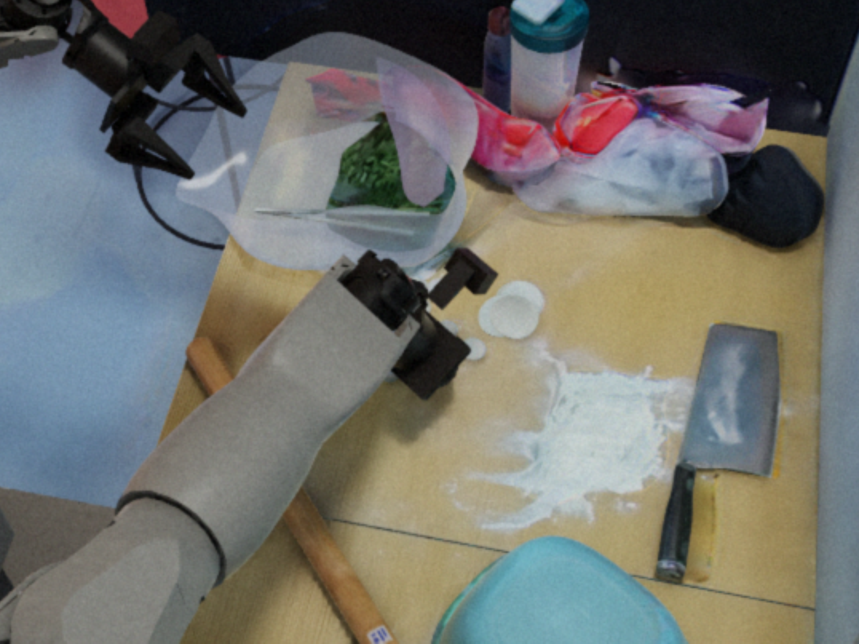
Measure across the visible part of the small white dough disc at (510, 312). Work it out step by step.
Actual size ≈ 5.1 cm
Edge pixels: (498, 300), (531, 333)
Apparent size = √((531 - 498)² + (333 - 300)²) = 47 px
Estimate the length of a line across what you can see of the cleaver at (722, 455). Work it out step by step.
Actual size ≈ 9.0 cm
Edge pixels: (680, 446), (772, 466)
Apparent size = √((772 - 680)² + (466 - 446)²) = 94 px
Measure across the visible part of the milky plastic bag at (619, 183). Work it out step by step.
Actual size ≈ 8.7 cm
Edge pixels: (619, 134), (619, 215)
Apparent size = 215 - 134 = 81 px
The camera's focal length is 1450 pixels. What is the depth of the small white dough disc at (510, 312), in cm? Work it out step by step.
Depth = focal length · actual size / apparent size = 1450 · 5.1 / 47 = 157.3 cm
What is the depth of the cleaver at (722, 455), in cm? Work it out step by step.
Depth = focal length · actual size / apparent size = 1450 · 9.0 / 94 = 138.8 cm
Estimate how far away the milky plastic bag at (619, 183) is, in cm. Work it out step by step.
Depth = focal length · actual size / apparent size = 1450 · 8.7 / 81 = 155.7 cm
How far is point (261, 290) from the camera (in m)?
1.539
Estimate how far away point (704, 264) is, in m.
1.544
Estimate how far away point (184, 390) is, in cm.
147.1
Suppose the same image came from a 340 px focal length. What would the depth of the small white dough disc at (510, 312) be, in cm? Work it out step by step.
Depth = focal length · actual size / apparent size = 340 · 5.1 / 47 = 36.9 cm
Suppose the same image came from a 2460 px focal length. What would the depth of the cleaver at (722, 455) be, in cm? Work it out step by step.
Depth = focal length · actual size / apparent size = 2460 · 9.0 / 94 = 235.5 cm
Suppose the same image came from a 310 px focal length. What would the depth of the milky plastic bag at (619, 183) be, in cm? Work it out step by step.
Depth = focal length · actual size / apparent size = 310 · 8.7 / 81 = 33.3 cm
